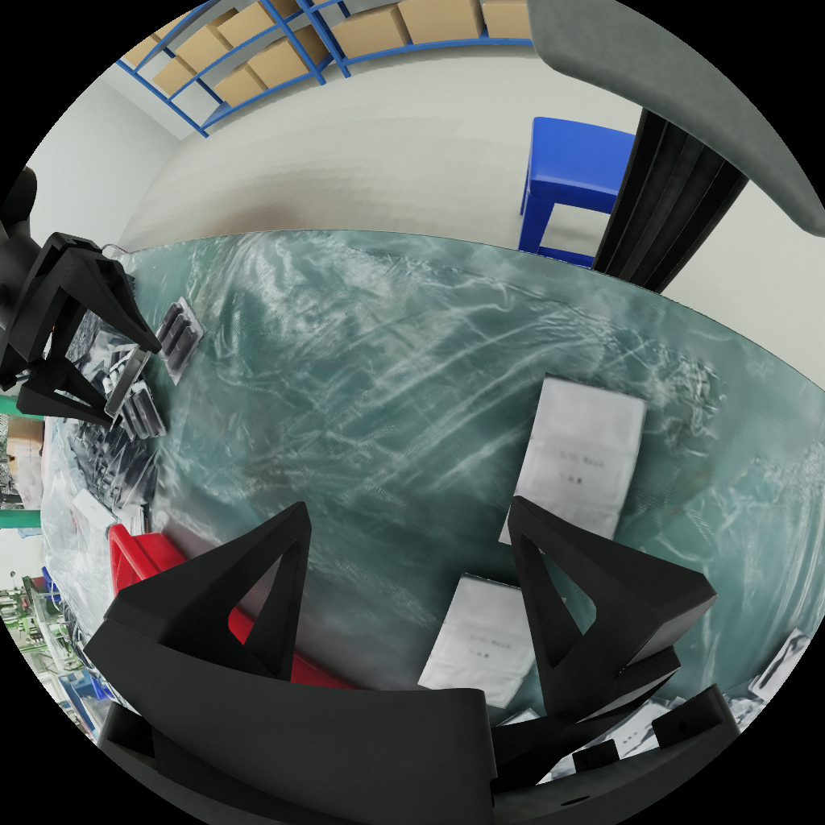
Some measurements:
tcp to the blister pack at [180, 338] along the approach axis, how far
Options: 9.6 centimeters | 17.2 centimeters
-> 17.2 centimeters
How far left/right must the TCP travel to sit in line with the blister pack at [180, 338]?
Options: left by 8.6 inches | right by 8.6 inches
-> left by 8.6 inches
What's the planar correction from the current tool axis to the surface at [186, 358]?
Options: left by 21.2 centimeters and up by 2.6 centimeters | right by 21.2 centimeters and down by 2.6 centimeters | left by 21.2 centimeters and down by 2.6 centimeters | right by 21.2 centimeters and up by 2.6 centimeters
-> left by 21.2 centimeters and up by 2.6 centimeters
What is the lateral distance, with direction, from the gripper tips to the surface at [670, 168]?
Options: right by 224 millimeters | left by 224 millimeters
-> right by 224 millimeters
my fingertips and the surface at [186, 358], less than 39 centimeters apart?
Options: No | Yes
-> Yes
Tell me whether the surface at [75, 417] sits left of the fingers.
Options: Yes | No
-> Yes
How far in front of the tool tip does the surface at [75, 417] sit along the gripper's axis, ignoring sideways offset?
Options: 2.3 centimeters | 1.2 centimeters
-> 2.3 centimeters
